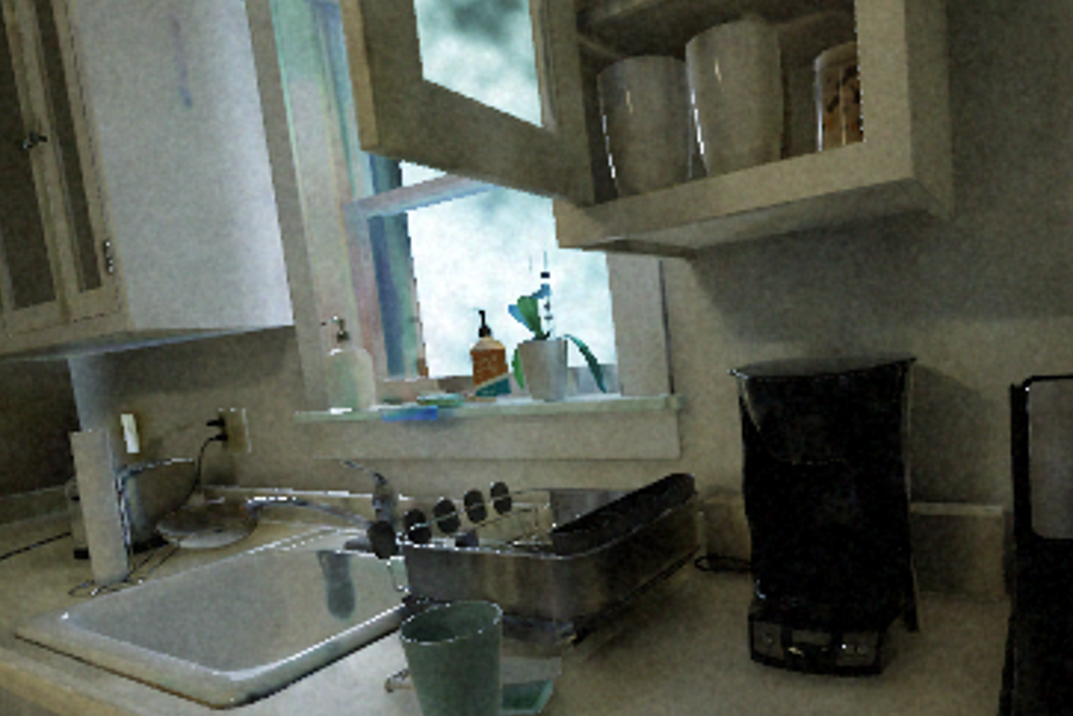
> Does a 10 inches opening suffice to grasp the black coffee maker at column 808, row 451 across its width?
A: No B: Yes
B
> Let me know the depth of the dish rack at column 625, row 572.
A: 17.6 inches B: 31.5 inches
B
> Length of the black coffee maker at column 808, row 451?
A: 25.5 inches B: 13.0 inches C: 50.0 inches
B
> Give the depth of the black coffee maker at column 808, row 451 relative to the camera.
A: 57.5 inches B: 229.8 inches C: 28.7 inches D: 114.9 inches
C
